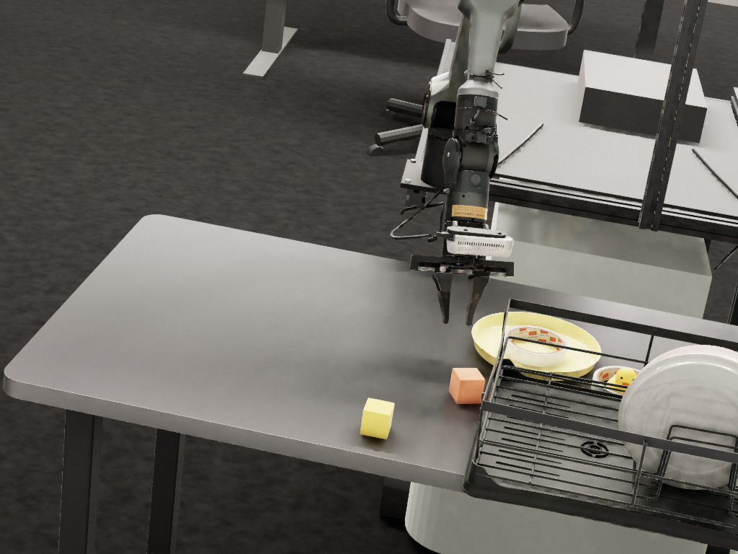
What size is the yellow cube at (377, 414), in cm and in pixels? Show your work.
Physical size ≈ 4.7 cm
Opposite edges: (373, 437), (380, 400)
Size in pixels = √((380 − 373)² + (437 − 400)²) = 38 px
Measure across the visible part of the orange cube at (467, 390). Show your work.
Physical size ≈ 4.8 cm
Opposite edges: (467, 367), (467, 403)
Size in pixels = 403 − 367 = 36 px
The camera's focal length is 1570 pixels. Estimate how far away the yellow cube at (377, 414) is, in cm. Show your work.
Depth = focal length × physical size / size in pixels = 1570 × 4.7 / 38 = 194.2 cm
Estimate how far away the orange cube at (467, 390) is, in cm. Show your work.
Depth = focal length × physical size / size in pixels = 1570 × 4.8 / 36 = 209.3 cm
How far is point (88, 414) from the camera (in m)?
2.04
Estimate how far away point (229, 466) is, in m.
3.07
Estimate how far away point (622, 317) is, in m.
2.37
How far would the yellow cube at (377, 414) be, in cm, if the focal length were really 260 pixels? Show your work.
Depth = focal length × physical size / size in pixels = 260 × 4.7 / 38 = 32.2 cm
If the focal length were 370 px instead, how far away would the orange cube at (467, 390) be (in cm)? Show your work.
Depth = focal length × physical size / size in pixels = 370 × 4.8 / 36 = 49.3 cm
